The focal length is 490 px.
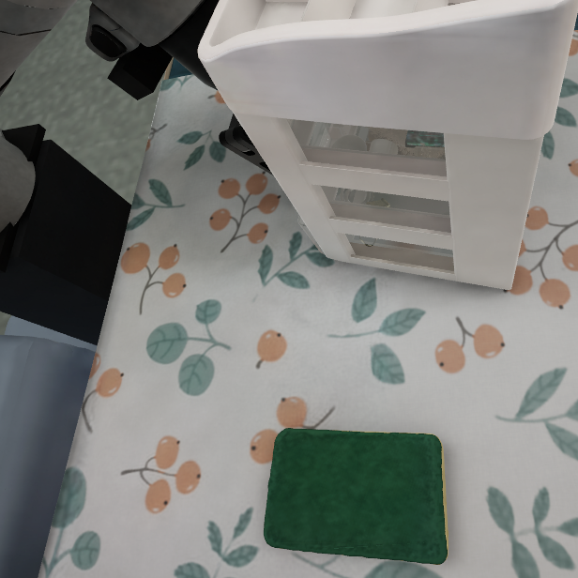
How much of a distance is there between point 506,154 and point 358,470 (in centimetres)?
20.8

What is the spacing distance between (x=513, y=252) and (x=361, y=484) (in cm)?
16.9

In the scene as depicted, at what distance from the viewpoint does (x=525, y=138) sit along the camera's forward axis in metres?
0.182

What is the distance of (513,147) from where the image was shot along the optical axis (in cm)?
19.3

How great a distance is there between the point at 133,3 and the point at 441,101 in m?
0.208

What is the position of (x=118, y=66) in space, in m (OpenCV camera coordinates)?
(-0.121, -0.163, 0.367)

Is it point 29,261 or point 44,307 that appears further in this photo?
point 44,307

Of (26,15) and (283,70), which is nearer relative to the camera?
(283,70)

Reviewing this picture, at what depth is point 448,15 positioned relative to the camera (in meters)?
0.147

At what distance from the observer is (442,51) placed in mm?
157

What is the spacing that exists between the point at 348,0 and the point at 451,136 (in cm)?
8.5

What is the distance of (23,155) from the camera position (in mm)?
550

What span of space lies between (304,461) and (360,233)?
15.1 centimetres

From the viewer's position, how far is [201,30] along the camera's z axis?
309 mm

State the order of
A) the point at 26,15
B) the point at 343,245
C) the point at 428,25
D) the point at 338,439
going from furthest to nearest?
the point at 343,245 > the point at 338,439 > the point at 26,15 > the point at 428,25

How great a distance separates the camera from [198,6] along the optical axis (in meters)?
0.304

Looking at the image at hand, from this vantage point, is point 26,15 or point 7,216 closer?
point 26,15

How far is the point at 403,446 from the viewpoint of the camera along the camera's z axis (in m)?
0.304

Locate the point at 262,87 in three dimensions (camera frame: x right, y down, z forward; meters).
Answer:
(-0.010, -0.088, 0.212)

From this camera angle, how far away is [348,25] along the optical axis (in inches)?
6.62

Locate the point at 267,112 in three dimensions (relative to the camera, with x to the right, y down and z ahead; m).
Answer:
(-0.009, -0.083, 0.228)

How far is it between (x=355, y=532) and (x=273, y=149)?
0.740 ft

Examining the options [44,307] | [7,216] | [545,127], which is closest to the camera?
[545,127]
